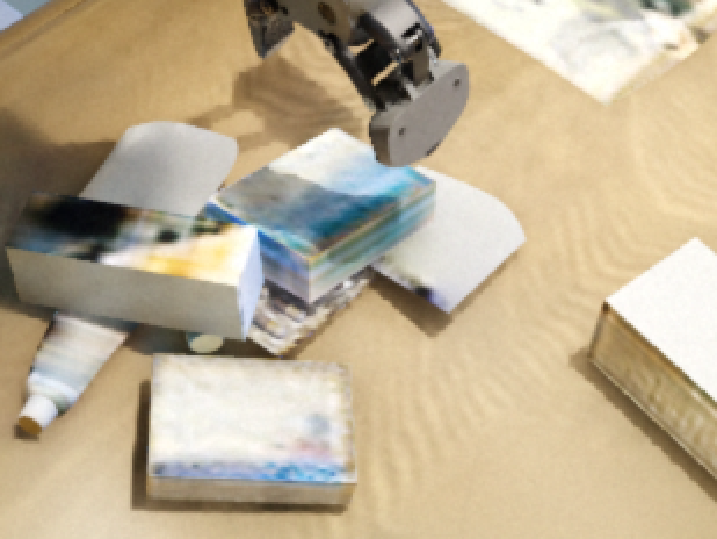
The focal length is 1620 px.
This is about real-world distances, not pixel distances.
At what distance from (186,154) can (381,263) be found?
0.12 m

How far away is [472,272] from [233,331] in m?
0.14

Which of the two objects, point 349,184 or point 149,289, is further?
point 349,184

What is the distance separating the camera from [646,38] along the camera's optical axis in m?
1.05

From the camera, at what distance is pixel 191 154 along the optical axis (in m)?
0.90

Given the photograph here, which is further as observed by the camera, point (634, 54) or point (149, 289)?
point (634, 54)

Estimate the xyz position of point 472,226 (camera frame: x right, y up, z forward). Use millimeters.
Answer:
(64, 24, 910)

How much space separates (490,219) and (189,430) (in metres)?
0.23

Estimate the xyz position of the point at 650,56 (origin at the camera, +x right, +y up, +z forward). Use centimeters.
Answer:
(18.8, 13.7, 103.8)

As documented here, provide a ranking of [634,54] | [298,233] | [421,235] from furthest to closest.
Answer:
1. [634,54]
2. [421,235]
3. [298,233]

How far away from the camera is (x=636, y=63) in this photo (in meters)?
1.03

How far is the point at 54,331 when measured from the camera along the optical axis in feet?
2.74

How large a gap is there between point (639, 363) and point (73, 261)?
29.5 cm

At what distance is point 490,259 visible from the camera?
2.917 ft

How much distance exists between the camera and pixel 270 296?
86.3 centimetres

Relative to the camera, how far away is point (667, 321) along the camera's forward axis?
837 mm

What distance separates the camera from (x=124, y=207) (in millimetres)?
837
